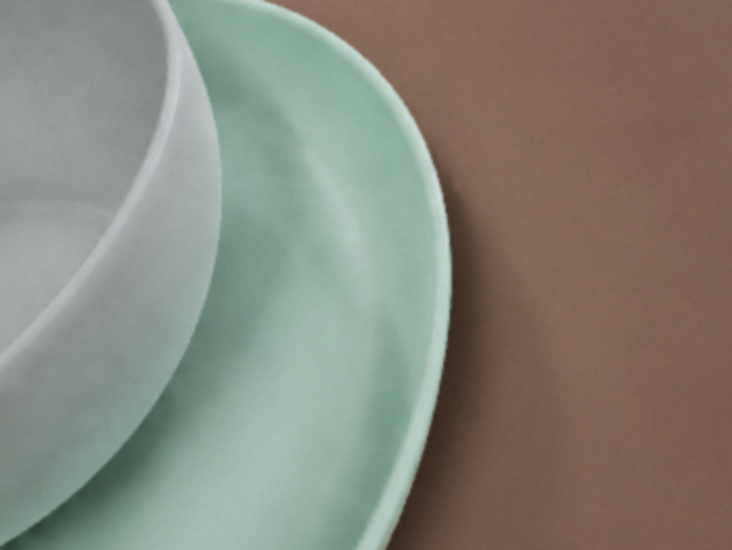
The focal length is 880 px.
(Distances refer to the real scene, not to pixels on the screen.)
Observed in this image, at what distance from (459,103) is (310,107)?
1.16 inches

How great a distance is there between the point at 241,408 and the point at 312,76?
0.224 ft

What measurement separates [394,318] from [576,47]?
7.4cm

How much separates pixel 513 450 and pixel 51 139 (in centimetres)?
11.3

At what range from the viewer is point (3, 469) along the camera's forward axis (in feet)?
0.328

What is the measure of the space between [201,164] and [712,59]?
0.102 meters

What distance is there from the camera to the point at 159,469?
13.6 cm

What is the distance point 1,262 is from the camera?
170mm

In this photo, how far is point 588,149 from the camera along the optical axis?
0.161 metres

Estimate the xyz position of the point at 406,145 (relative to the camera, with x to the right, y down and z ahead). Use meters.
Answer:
(0.006, -0.021, 0.142)

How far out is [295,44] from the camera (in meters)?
0.171

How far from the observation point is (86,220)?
172 millimetres

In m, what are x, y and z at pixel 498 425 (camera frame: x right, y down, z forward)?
(0.020, 0.022, 0.132)

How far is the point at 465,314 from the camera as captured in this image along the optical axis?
145 mm

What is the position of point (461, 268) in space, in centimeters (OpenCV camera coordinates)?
(1.6, -0.1, 15.1)

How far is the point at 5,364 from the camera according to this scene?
0.093m

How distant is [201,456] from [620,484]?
0.202ft

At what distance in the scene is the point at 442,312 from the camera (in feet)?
0.391
